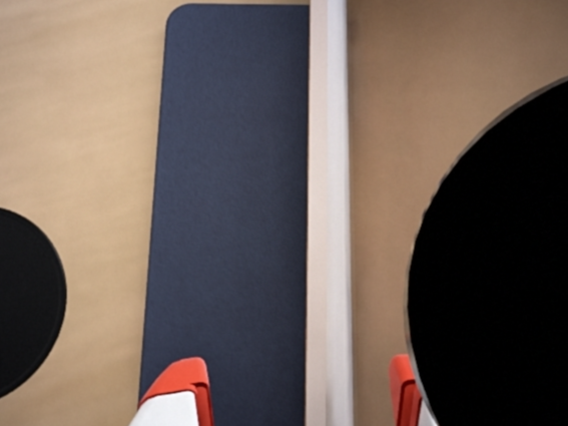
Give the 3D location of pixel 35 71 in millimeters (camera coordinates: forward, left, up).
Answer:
(179, 75, 43)

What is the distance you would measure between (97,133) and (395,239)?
0.090 m

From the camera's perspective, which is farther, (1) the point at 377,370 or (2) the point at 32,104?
(2) the point at 32,104

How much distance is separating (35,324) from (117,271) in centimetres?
2.6

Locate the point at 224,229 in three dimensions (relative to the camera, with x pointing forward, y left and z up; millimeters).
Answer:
(162, 16, -4)

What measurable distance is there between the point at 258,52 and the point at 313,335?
99 mm

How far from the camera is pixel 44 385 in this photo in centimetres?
15.6

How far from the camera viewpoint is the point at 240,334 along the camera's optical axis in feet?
0.507

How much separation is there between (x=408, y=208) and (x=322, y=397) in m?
0.070

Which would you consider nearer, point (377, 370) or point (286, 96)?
point (377, 370)

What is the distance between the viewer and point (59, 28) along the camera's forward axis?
0.598ft

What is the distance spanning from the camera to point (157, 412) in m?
0.086

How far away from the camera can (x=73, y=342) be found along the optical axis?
0.158 m

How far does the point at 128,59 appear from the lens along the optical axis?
0.179 m

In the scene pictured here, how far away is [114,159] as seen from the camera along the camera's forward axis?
0.171m

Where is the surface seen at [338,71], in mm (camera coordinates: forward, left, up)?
(139, -13, 33)

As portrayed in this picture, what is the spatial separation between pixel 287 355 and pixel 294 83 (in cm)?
7.6

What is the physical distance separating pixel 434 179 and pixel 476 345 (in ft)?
0.478

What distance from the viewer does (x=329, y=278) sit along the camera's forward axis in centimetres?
11.0

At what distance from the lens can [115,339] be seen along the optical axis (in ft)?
0.519
